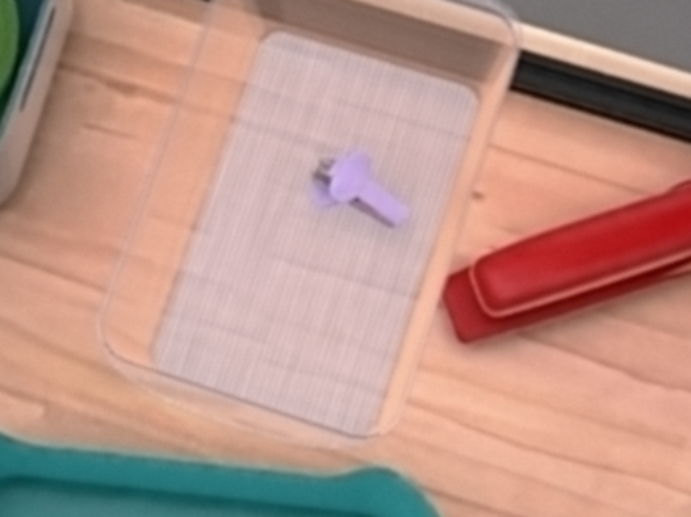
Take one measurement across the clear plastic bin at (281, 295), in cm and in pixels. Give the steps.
Physical span ≈ 15.8 cm
Edges: (159, 142), (458, 242)
Span in the image = √((458 - 159)² + (242 - 142)²) = 315 px
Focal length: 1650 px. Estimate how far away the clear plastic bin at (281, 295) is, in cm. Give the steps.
Depth = focal length · physical span / span in the image = 1650 · 15.8 / 315 = 82.8 cm
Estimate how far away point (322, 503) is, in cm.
86.1
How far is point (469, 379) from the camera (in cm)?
89.1
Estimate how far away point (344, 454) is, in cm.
88.8
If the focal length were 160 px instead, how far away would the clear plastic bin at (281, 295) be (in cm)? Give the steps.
Depth = focal length · physical span / span in the image = 160 · 15.8 / 315 = 8.0 cm
